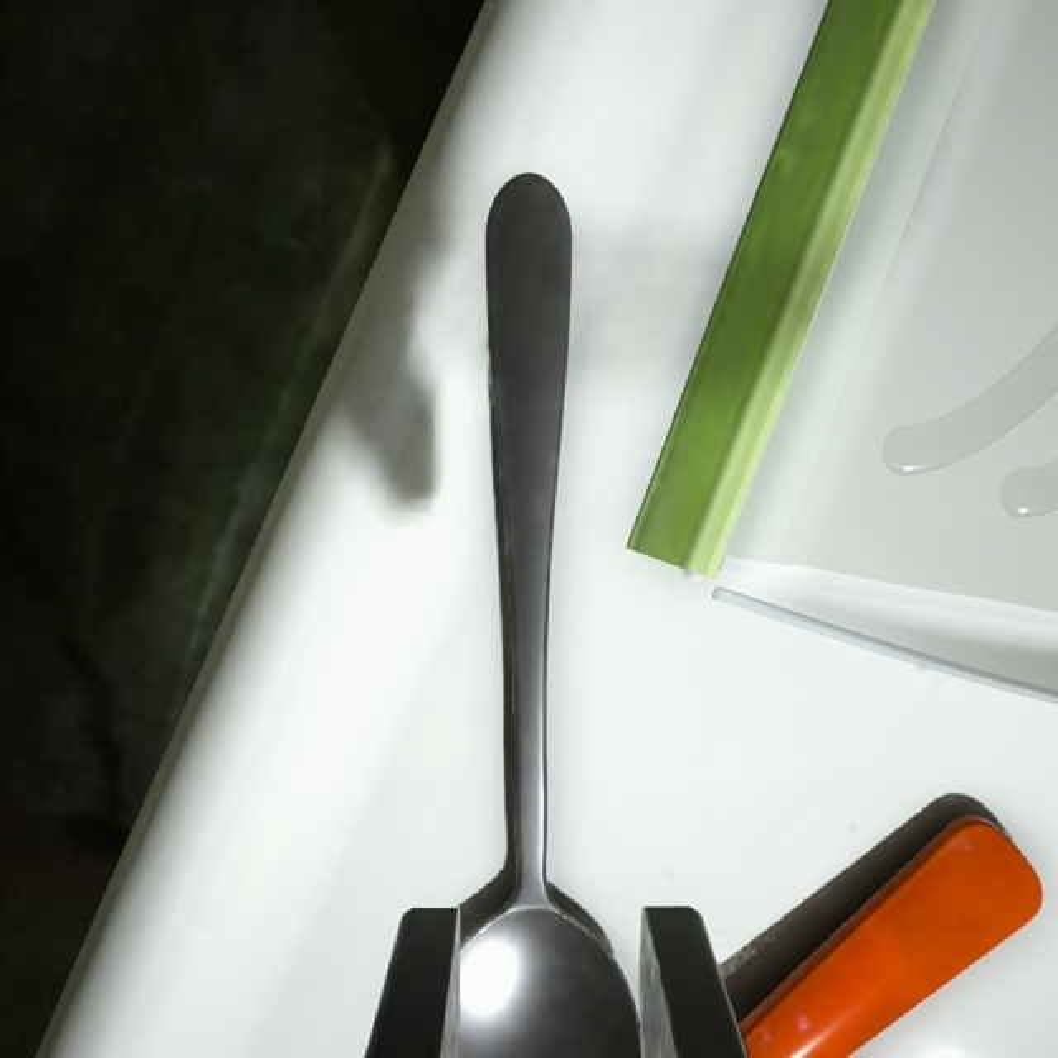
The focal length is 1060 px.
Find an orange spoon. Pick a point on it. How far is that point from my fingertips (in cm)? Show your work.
Where the fingertips would meet: pixel (553, 989), depth ≈ 12.0 cm
Orange spoon: pixel (921, 948), depth ≈ 18.4 cm
Forward = object depth - fingertip depth = 18.4 - 12.0 = 6.4 cm
Right of the fingertips ≈ 6.6 cm
Down from the fingertips ≈ 2.1 cm
Straight-line distance = √(forward² + right² + down²) = √(6.4² + 6.6² + 2.1²) = 9.4 cm
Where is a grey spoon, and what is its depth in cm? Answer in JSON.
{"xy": [567, 991], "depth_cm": 19.0}
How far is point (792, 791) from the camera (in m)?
0.188
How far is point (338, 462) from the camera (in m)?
0.179
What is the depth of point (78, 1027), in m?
0.194
